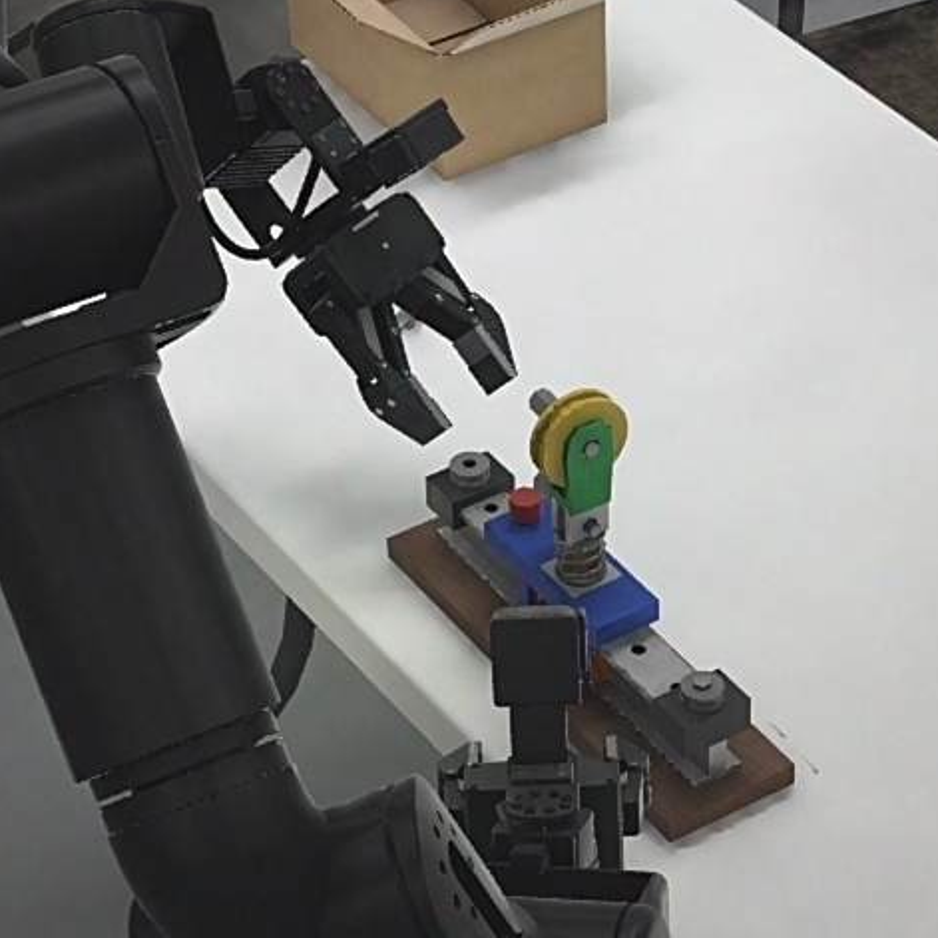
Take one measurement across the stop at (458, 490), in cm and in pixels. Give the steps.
Physical size ~ 5.0 cm
Edges: (432, 511), (499, 460)
Size in pixels = sqrt((499 - 432)**2 + (511 - 460)**2) = 84 px
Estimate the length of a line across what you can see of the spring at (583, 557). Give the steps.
Physical size ~ 3.0 cm
Edges: (556, 557), (607, 557)
Size in pixels = 607 - 556 = 51 px
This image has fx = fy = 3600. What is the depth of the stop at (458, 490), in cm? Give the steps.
Depth = focal length * physical size / size in pixels = 3600 * 5.0 / 84 = 214.3 cm
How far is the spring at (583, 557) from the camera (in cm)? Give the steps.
Depth = focal length * physical size / size in pixels = 3600 * 3.0 / 51 = 211.8 cm
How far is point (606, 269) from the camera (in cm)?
238.1
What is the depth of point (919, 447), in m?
2.22
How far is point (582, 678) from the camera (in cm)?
202.1
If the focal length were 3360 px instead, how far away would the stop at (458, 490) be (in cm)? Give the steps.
Depth = focal length * physical size / size in pixels = 3360 * 5.0 / 84 = 200.0 cm
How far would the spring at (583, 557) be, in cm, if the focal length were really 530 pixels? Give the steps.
Depth = focal length * physical size / size in pixels = 530 * 3.0 / 51 = 31.2 cm
